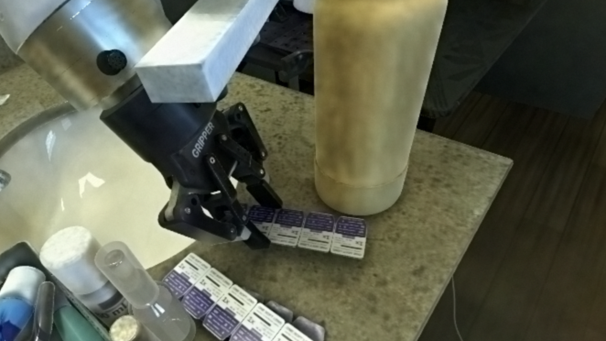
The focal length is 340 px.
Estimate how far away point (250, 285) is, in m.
0.323
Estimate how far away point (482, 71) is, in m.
0.505
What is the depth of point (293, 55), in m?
0.519
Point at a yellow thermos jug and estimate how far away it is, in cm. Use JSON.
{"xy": [357, 54], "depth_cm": 23.2}
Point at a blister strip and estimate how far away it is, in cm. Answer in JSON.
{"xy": [319, 229], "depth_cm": 32.3}
